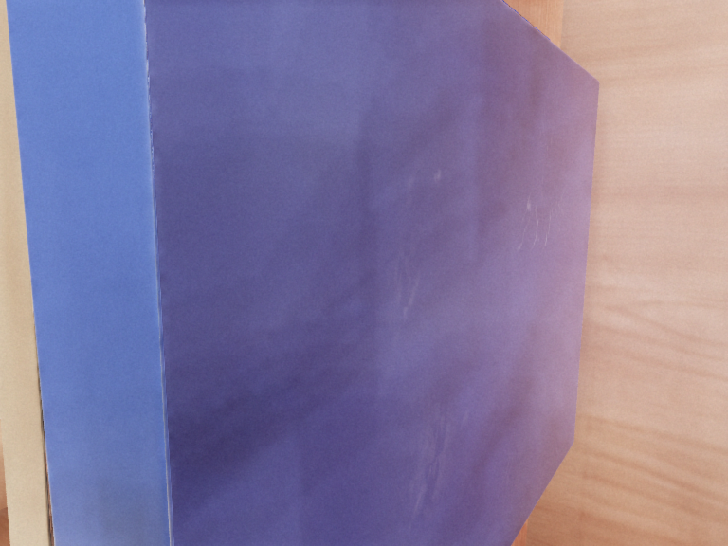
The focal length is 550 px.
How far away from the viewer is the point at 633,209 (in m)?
0.38

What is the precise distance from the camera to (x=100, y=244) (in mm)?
89

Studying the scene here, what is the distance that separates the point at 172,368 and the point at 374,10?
9.0 centimetres

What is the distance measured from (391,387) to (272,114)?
0.264 ft

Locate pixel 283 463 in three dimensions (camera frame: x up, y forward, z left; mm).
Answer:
(-39, 112, 16)

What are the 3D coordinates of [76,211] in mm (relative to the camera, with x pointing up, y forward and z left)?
(10, 91, 48)

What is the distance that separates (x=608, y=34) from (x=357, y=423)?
0.35m

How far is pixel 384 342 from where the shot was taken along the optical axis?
0.14 m

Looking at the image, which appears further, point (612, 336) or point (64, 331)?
point (612, 336)

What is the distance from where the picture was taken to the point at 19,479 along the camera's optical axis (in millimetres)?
118

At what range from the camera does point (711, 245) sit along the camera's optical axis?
35.3cm

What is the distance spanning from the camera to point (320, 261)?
0.12 meters

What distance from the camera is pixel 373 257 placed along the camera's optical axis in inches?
5.26

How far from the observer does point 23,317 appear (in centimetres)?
10.9

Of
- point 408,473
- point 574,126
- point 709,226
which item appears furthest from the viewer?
point 709,226

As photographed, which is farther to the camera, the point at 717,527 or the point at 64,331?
the point at 717,527

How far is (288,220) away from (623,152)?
0.34 metres

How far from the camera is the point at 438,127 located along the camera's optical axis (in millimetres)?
157

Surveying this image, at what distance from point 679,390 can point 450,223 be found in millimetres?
293

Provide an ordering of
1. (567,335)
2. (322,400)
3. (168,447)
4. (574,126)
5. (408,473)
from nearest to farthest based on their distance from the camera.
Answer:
1. (168,447)
2. (322,400)
3. (408,473)
4. (574,126)
5. (567,335)

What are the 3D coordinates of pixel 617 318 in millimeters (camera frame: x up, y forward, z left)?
(-33, 389, -181)

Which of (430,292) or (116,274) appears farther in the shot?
(430,292)
